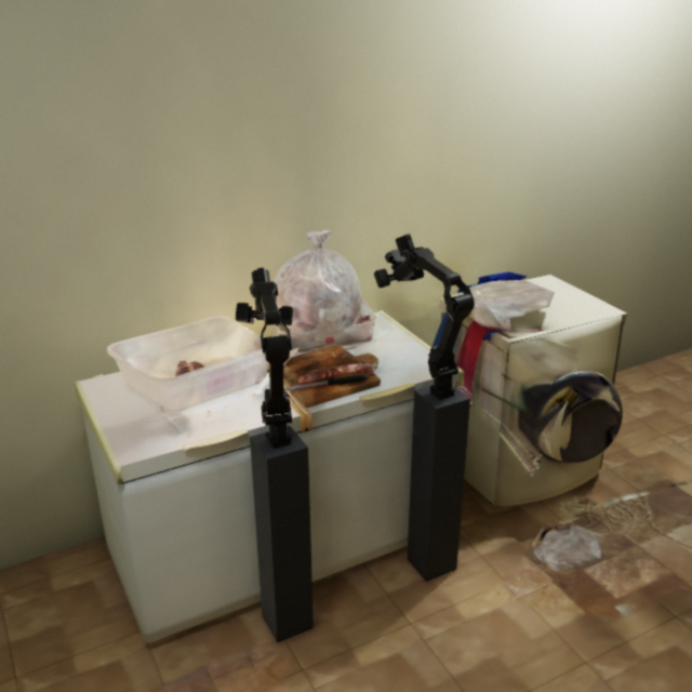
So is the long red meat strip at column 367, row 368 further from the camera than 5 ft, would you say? yep
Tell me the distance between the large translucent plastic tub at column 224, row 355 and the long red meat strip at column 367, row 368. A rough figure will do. roughly 2 ft
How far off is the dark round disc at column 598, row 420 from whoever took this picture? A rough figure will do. roughly 11 ft
